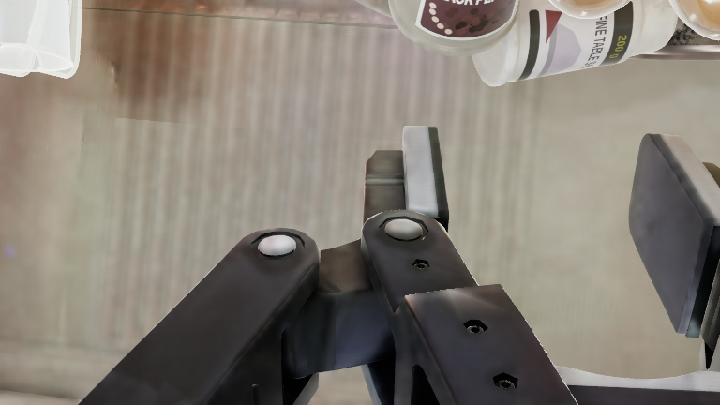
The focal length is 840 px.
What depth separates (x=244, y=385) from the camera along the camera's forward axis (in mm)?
100

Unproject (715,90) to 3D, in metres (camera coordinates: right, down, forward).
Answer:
(0.169, -0.053, 0.399)

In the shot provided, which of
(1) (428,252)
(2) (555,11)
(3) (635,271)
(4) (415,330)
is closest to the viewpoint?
(4) (415,330)

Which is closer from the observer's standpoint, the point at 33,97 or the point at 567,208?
the point at 567,208

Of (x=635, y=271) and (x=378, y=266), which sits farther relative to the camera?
(x=635, y=271)

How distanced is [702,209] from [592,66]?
0.617 ft

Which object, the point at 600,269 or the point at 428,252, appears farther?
the point at 600,269

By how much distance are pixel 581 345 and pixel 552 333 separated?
15 mm

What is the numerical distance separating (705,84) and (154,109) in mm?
273

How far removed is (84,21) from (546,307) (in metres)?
0.28

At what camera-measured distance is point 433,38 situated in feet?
0.89

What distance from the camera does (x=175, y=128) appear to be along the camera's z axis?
0.43 meters

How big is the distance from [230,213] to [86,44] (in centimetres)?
11.7

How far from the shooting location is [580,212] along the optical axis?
406 mm

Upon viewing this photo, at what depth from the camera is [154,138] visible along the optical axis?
0.43 metres

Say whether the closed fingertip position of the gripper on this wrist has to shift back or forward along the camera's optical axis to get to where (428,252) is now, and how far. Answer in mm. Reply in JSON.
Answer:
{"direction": "back", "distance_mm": 52}

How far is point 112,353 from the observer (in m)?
0.43

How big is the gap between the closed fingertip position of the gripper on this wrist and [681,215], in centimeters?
3.6

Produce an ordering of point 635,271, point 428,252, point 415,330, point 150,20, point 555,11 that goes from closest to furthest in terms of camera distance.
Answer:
1. point 415,330
2. point 428,252
3. point 555,11
4. point 635,271
5. point 150,20

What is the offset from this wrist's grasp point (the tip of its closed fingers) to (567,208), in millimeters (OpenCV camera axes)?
(67, 8, 238)

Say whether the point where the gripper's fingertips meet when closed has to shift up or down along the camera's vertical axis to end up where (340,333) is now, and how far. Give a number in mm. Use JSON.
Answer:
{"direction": "down", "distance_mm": 24}

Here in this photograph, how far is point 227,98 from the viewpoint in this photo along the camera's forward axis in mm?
428

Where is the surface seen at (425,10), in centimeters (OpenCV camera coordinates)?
(2.0, -6.0, 26.0)

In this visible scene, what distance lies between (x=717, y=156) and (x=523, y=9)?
16.5 centimetres

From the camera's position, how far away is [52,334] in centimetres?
43.8

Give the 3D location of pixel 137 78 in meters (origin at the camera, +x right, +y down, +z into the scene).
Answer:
(-0.115, -0.064, 0.434)

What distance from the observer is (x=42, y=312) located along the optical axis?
0.44 metres
